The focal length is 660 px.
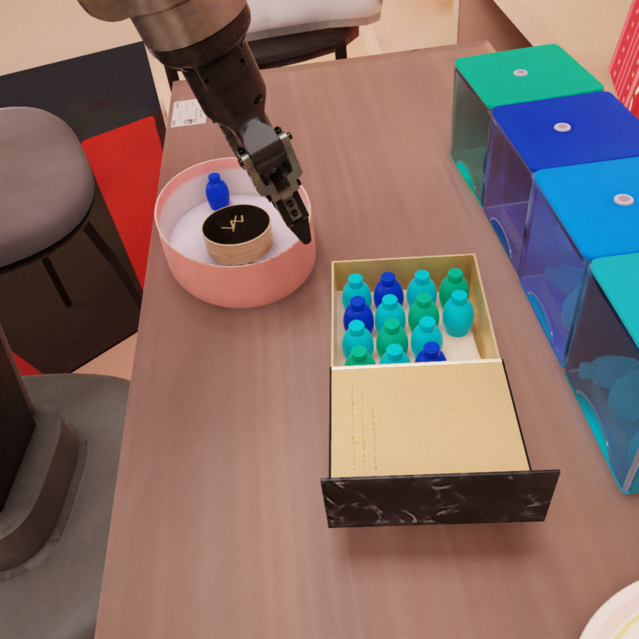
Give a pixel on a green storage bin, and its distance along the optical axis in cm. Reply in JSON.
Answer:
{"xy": [536, 69], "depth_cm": 69.7}

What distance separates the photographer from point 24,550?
87.9 centimetres

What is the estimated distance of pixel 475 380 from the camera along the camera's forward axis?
0.480m

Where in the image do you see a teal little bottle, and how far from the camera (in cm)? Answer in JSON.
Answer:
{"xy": [455, 322], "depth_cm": 56.5}

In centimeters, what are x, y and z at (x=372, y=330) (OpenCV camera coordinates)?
(4.6, 1.0, 58.2)

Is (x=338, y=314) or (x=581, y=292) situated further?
(x=338, y=314)

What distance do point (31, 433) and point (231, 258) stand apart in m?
0.481

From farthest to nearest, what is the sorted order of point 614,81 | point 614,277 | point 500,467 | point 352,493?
1. point 614,81
2. point 614,277
3. point 500,467
4. point 352,493

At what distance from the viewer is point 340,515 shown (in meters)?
0.394

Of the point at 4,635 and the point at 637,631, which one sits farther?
the point at 4,635

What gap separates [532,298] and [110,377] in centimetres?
79.6

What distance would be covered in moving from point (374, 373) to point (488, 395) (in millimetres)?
83

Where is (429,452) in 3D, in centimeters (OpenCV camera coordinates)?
(7.3, 8.7, 43.8)

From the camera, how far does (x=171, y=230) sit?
2.451 ft

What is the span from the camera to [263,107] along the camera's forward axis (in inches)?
18.47

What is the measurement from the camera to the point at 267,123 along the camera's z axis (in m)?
0.466

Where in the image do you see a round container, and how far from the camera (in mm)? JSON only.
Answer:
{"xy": [221, 239], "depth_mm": 683}

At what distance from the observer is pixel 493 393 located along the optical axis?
1.542 ft

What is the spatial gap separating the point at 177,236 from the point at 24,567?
50.5 centimetres

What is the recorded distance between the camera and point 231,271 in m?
0.615
